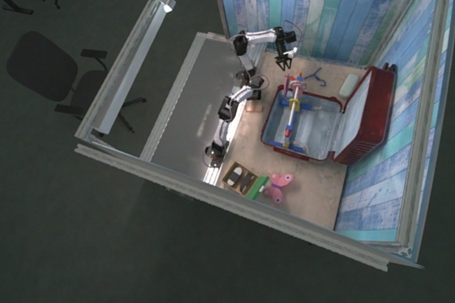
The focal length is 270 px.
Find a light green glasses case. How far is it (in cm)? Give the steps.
Pixel: (347, 91)
Edge pixels: (342, 97), (355, 74)
Apparent size = √((355 − 342)² + (97 − 74)²) = 26 px
True size ≈ 17.9 cm
Depth = focal length × true size ÷ apparent size = 270 × 17.9 ÷ 26 = 185.9 cm
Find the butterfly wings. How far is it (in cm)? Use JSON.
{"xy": [274, 187], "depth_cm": 166.0}
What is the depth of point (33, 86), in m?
2.26
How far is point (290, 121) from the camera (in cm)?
145.1
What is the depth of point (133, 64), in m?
1.05
